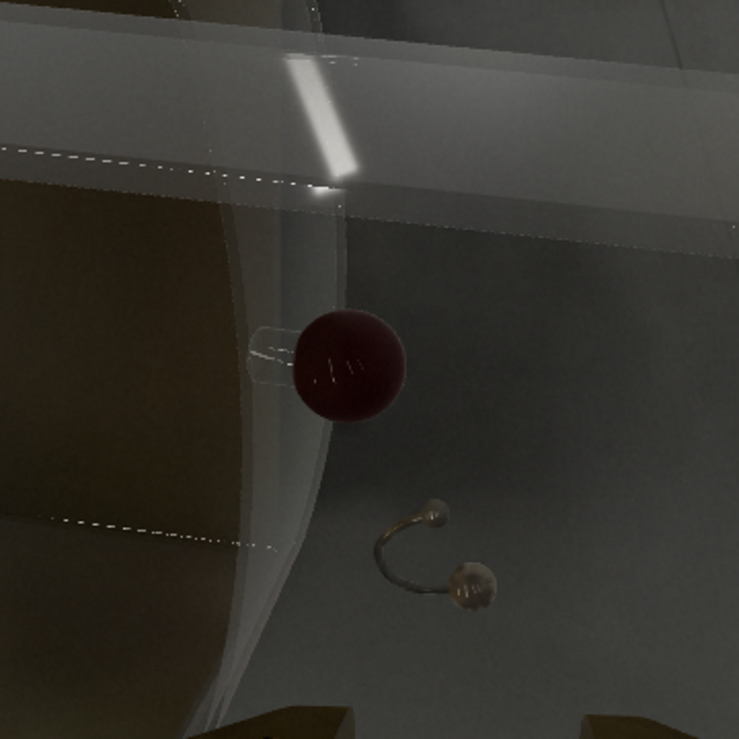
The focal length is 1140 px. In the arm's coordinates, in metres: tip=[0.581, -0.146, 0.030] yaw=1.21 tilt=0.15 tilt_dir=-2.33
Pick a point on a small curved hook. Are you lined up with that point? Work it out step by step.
Small curved hook: pixel (479, 590)
Spot straight below the gripper: (508, 588)
Offset right in the picture ~ -0.003 m
Offset up in the picture ~ 0.002 m
Picture right, in the arm's axes = (cos(yaw), sin(yaw)) = (cos(1.21), sin(1.21)) = (0.353, 0.936)
Picture up, in the arm's axes = (-sin(yaw), cos(yaw)) = (-0.936, 0.353)
Move = offset right * picture right + offset up * picture up = -0.003 * (0.353, 0.936) + 0.002 * (-0.936, 0.353) = (-0.003, -0.002) m
New position = tip + move = (0.581, -0.146) + (-0.003, -0.002) = (0.578, -0.148) m
Length of the move = sqrt((-0.003)**2 + (-0.002)**2) = 0.004 m
Lined up (within 0.02 m)? 0.004 < 0.02, so yes
